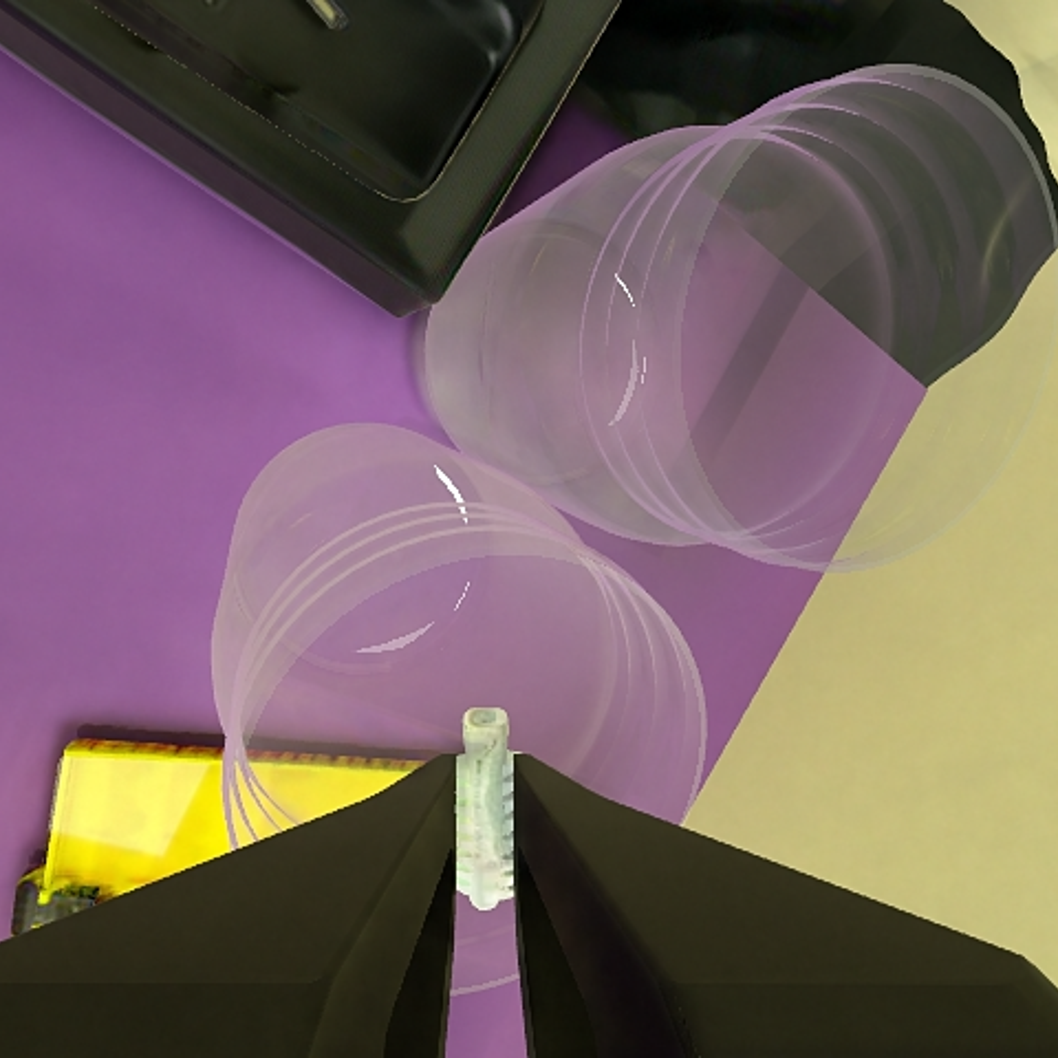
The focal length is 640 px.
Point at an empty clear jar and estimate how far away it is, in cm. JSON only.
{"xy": [697, 362], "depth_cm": 22.2}
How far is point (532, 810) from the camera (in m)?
0.071
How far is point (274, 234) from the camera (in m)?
0.201
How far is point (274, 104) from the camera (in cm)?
19.4
